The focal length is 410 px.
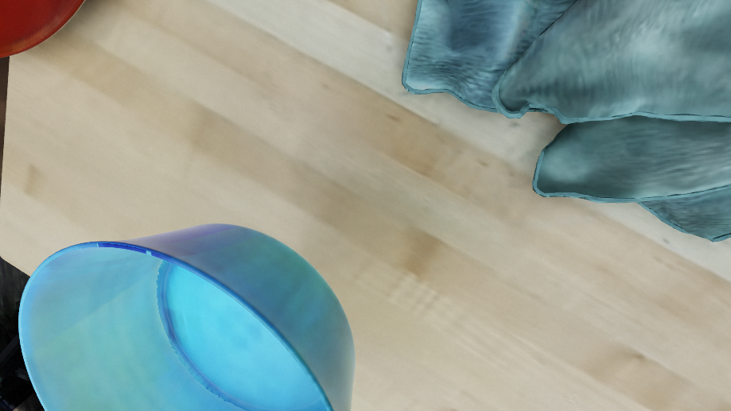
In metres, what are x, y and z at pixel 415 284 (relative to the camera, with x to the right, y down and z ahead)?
(0.027, 0.044, 0.233)

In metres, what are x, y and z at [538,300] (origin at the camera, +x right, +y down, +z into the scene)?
(0.089, 0.050, 0.220)

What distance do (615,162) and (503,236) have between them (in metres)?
0.061

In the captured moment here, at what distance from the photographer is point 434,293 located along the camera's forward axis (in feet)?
0.762

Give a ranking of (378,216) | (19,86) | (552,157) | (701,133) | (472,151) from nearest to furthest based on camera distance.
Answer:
(701,133), (552,157), (472,151), (378,216), (19,86)

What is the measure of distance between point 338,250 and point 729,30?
0.184m

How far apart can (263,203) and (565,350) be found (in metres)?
0.185

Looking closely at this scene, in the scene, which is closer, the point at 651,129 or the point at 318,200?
the point at 651,129

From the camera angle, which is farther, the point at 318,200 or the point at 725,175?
the point at 318,200

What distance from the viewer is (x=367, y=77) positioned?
19.8 cm

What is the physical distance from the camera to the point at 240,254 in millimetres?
117

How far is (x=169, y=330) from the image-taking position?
0.576 ft

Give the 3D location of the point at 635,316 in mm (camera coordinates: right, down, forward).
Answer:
(132, 55, 212)

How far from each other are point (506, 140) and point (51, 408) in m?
0.215

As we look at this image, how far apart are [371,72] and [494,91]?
0.204ft

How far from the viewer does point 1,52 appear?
20.9 cm

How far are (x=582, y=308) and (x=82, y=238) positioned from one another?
32.4 cm

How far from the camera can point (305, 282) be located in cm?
12.8

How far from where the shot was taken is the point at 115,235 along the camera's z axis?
0.893 ft

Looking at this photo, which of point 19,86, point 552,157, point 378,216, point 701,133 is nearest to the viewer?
point 701,133

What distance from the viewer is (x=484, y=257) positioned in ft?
0.716

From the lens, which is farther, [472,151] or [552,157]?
[472,151]

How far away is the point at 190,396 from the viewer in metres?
0.175
